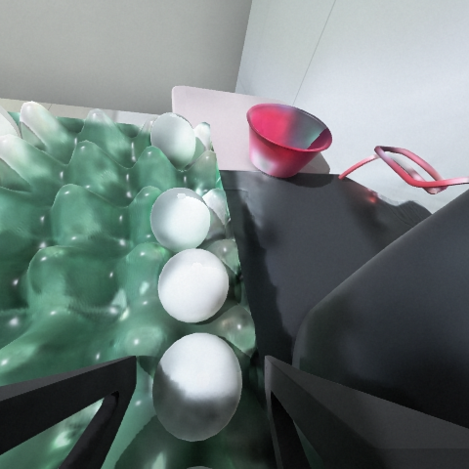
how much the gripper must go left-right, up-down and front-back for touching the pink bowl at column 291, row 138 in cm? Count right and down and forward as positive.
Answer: [+12.5, -24.3, +30.6]
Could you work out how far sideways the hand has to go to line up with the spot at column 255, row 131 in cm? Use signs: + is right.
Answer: +4.7
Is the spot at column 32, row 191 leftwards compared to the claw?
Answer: Yes
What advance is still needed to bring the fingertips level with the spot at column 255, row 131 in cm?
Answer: 20.7
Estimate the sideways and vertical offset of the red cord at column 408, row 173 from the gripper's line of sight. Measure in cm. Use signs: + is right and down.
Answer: [+26.8, -14.9]
